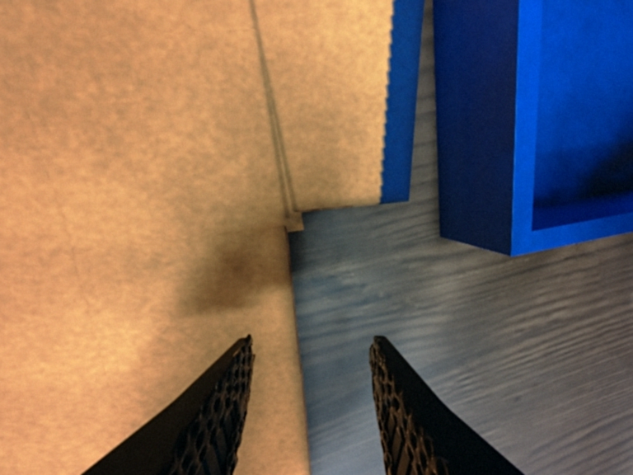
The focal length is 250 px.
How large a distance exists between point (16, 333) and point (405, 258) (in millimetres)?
165

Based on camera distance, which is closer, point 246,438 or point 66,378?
point 66,378

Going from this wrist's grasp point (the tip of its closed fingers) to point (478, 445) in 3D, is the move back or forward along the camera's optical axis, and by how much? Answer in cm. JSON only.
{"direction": "back", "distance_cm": 4.6}

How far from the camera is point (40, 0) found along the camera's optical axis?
0.080 m

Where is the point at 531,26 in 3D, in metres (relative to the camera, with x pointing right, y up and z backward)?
(0.064, 0.063, -0.074)

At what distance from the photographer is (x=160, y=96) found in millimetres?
90

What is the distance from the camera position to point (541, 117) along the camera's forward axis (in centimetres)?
12.0

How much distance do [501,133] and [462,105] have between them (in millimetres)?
22

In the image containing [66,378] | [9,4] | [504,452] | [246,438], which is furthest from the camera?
[504,452]

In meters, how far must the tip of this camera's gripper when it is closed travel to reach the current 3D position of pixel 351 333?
0.042

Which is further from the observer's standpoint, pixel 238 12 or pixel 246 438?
pixel 246 438

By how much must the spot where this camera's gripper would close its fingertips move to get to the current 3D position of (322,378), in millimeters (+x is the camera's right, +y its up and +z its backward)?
(5, -30, -38)

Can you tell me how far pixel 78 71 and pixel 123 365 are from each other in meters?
0.112

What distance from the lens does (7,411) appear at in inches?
3.96

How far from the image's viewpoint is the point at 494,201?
9.1 centimetres

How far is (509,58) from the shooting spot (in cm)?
7.8

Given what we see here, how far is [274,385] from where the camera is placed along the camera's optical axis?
120 millimetres

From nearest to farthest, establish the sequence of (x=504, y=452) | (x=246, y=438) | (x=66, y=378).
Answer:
(x=66, y=378), (x=246, y=438), (x=504, y=452)

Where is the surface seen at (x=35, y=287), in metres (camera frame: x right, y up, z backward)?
(-0.106, -0.019, -0.094)

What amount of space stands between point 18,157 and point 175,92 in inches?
2.25

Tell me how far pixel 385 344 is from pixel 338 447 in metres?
0.101

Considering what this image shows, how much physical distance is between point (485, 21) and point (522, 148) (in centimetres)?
4.4

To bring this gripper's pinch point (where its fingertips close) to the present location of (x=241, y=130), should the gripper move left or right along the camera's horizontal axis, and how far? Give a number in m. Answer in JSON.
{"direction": "left", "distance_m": 0.027}

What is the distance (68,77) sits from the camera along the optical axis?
0.085 metres

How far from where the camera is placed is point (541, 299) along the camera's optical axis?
0.147 metres

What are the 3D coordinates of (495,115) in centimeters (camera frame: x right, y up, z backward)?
(6.1, 4.2, -8.6)

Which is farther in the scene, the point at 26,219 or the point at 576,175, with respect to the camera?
the point at 576,175
